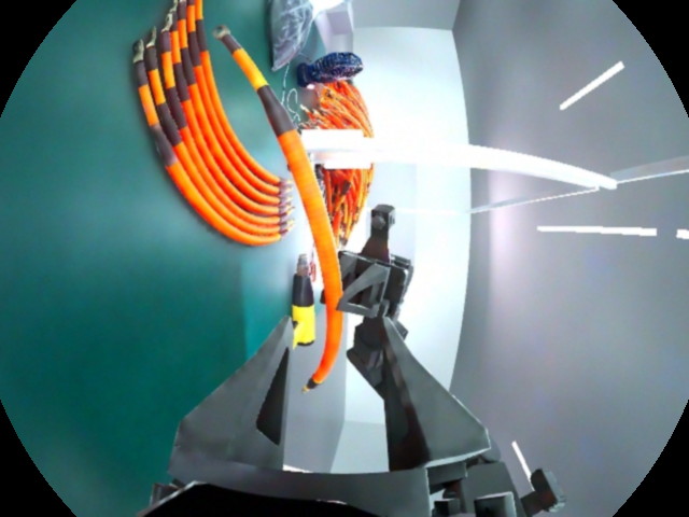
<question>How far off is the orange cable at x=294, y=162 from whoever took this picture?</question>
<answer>201 millimeters from the camera.</answer>
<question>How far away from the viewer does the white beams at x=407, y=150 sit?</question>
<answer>The white beams at x=407, y=150 sits about 656 millimeters away.</answer>
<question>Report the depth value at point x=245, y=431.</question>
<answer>61 millimeters.</answer>
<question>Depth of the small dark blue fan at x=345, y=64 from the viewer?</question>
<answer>About 592 millimeters from the camera.</answer>
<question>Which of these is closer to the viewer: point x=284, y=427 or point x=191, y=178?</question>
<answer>Point x=284, y=427, by the look of it.</answer>
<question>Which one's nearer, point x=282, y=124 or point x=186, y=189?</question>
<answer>I'd say point x=282, y=124.</answer>
